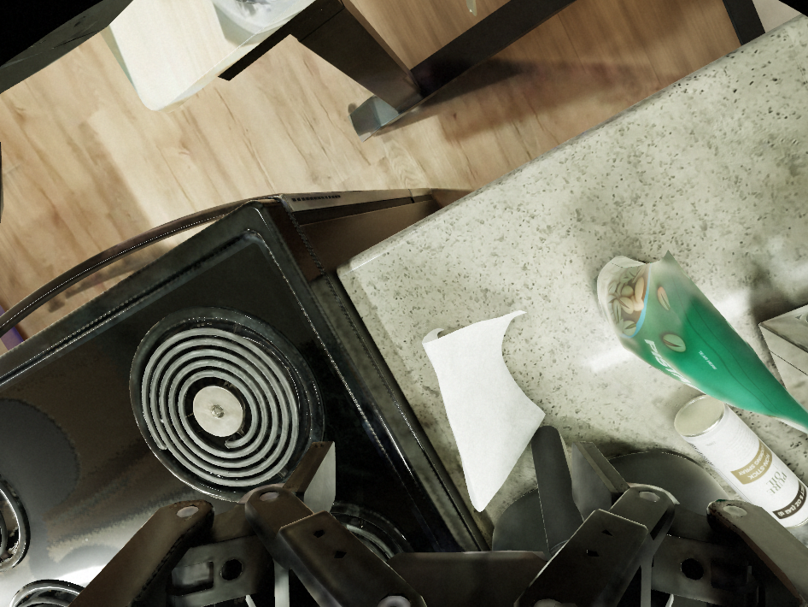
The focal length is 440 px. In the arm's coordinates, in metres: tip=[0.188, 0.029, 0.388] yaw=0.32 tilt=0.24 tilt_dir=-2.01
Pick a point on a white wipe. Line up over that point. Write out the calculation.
White wipe: at (470, 385)
Spot straight below the gripper: (490, 285)
Gap right in the image ≈ -0.013 m
Gap up in the image ≈ -0.073 m
Image right, in the arm's axes = (cos(yaw), sin(yaw)) = (cos(0.32), sin(0.32)) = (0.949, 0.315)
Image up, in the arm's axes = (-sin(yaw), cos(yaw)) = (-0.315, 0.949)
Move = gap right × image right + gap up × image up = -0.013 × (0.949, 0.315) + (-0.073) × (-0.315, 0.949) = (0.011, -0.073) m
New position = tip + move = (0.188, 0.029) + (0.011, -0.073) = (0.199, -0.044) m
Distance to move = √(0.011² + (-0.073)²) = 0.074 m
Lined up before the move (within 0.02 m)? 0.074 ≥ 0.02, so no
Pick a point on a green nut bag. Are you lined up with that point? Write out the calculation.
Green nut bag: at (708, 344)
Spot straight below the gripper: (490, 285)
Gap right in the image ≈ 0.150 m
Gap up in the image ≈ 0.001 m
Image right, in the arm's axes = (cos(yaw), sin(yaw)) = (cos(0.32), sin(0.32)) = (0.949, 0.315)
Image up, in the arm's axes = (-sin(yaw), cos(yaw)) = (-0.315, 0.949)
Move = gap right × image right + gap up × image up = 0.150 × (0.949, 0.315) + 0.001 × (-0.315, 0.949) = (0.142, 0.048) m
New position = tip + move = (0.188, 0.029) + (0.142, 0.048) = (0.330, 0.077) m
Distance to move = √(0.142² + 0.048²) = 0.150 m
Lined up (within 0.02 m)? 0.150 ≥ 0.02, so no
